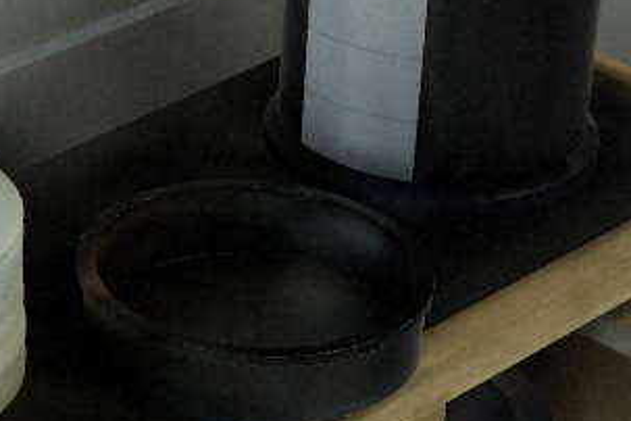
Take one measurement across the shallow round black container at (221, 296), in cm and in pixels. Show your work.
Actual size ≈ 6.8 cm
Opposite edges: (83, 303), (431, 303)
Apparent size = 431 - 83 = 348 px
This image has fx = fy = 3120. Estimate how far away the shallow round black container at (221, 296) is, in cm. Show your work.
Depth = focal length × actual size / apparent size = 3120 × 6.8 / 348 = 61.0 cm
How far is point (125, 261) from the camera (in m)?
0.638
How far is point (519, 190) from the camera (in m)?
0.669
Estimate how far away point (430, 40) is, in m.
0.651
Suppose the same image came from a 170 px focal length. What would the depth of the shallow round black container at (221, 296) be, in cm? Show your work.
Depth = focal length × actual size / apparent size = 170 × 6.8 / 348 = 3.3 cm
